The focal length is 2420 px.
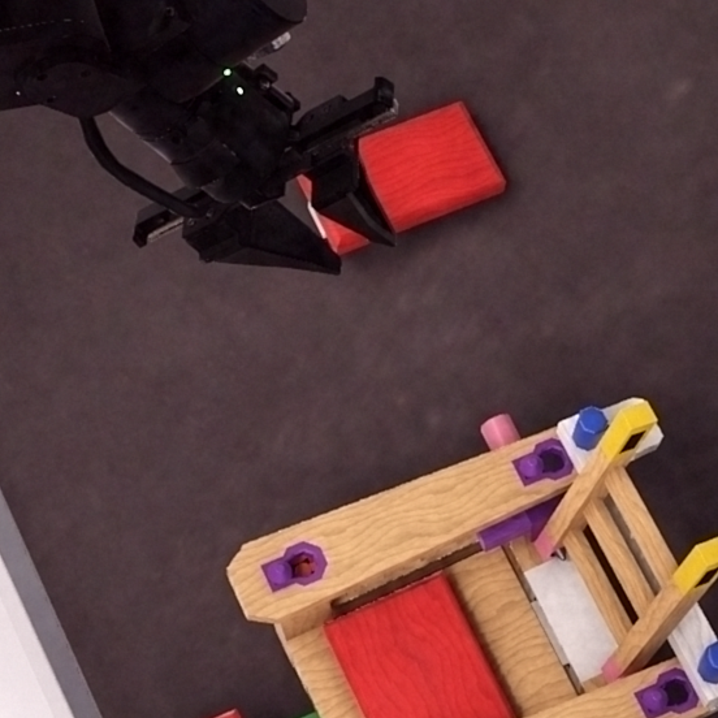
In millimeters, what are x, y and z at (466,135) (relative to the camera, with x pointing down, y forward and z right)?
(-140, 1523, 68)

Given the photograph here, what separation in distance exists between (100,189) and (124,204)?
1.9cm

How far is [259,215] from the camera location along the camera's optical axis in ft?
4.24

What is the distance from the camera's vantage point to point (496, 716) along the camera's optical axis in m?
1.32

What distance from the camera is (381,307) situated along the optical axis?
150.3cm

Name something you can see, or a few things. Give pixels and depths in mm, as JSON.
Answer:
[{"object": "long flat wooden plank", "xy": [403, 539], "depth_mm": 1308}, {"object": "peg", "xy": [595, 428], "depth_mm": 1299}]

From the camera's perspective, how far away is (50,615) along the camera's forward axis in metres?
2.22

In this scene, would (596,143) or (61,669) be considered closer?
(596,143)

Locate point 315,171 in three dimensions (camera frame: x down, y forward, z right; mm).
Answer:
(-97, 1248, -22)

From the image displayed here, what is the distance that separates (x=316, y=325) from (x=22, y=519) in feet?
0.71

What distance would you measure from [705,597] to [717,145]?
297 mm

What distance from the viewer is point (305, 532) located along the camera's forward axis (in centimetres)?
130.7

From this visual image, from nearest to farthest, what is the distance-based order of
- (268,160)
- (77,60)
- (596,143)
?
(77,60) → (268,160) → (596,143)

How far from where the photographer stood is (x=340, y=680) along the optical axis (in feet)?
4.43

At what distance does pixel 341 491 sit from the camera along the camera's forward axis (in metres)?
1.46

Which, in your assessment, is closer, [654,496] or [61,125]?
[654,496]

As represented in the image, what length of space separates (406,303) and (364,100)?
0.974ft

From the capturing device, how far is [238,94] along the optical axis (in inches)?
48.16
